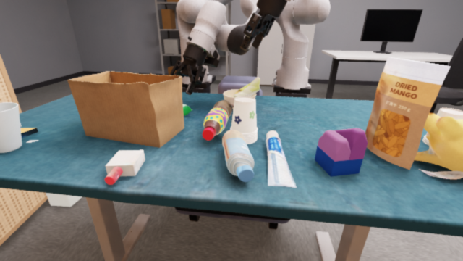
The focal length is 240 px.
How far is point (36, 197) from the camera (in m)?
1.374
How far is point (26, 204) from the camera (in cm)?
130.4
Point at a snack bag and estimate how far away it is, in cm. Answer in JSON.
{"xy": [247, 90], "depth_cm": 82.0}
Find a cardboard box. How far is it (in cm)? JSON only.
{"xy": [153, 100], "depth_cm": 55.9}
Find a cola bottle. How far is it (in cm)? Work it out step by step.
Pixel: (217, 118)
Endpoints: (209, 111), (227, 121)
Apparent span = √((227 - 209)² + (121 - 111)²) = 21 px
Actual span ≈ 5.7 cm
Distance from the camera = focal length × actual span / apparent span = 240 × 5.7 / 21 = 65.1 cm
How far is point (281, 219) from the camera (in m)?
1.159
